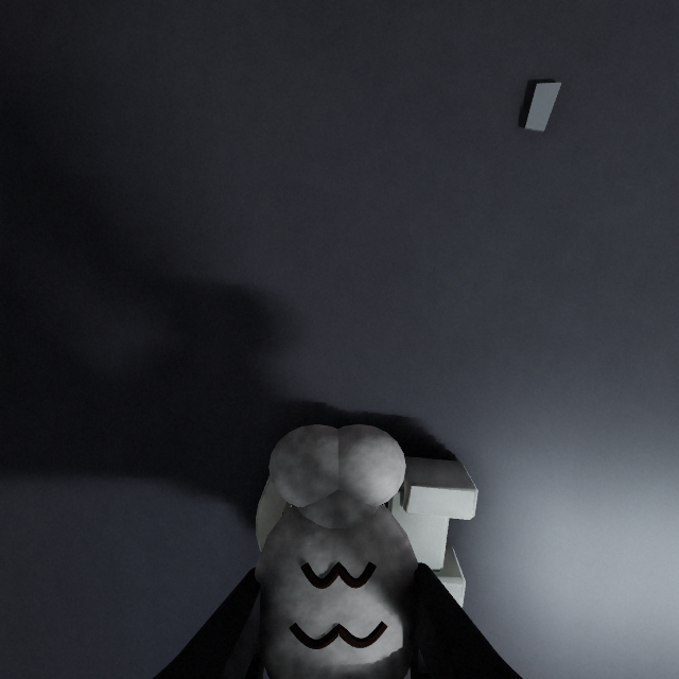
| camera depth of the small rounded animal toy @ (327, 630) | 3.6 in |
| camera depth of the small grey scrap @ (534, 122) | 4.8 in |
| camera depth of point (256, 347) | 5.2 in |
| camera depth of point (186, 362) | 5.2 in |
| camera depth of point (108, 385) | 5.3 in |
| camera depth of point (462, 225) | 5.0 in |
